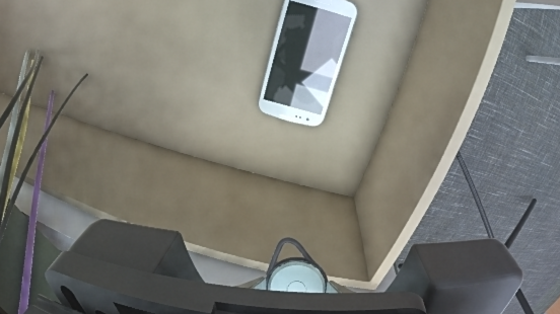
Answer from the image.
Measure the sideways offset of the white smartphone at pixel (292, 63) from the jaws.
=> 0.010 metres to the left
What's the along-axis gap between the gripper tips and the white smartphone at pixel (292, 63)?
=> 0.175 metres
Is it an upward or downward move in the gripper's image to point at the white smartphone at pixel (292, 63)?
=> up
